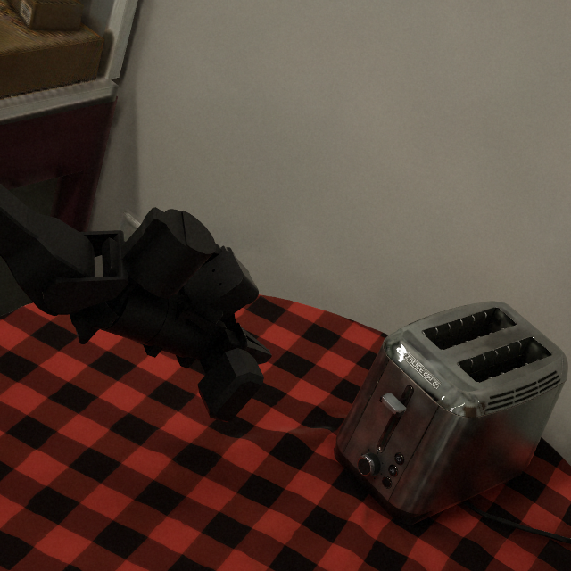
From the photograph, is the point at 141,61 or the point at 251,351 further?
the point at 141,61

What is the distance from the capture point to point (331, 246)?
2.001 metres

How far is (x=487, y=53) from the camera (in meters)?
1.725

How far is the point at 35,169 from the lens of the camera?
2.184 metres

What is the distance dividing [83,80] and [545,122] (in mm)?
806

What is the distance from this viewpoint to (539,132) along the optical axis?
5.588ft

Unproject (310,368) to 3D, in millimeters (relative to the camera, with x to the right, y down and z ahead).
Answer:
(31, 107, 1711)

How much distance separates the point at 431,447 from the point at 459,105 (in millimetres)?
524

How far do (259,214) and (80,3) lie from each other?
0.436 metres

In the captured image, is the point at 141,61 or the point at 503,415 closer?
the point at 503,415

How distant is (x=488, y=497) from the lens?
5.269ft

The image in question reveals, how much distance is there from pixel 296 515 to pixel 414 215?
551 mm

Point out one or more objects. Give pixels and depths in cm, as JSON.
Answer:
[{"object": "power cord", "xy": [503, 520], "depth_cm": 157.2}, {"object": "silver toaster", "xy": [432, 418], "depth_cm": 145.6}]

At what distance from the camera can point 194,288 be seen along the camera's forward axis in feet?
4.143

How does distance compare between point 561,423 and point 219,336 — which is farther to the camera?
point 561,423

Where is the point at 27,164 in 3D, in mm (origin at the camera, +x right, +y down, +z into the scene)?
(-418, -196, 2163)

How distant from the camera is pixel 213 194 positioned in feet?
7.039

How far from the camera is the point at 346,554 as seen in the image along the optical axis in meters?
1.459
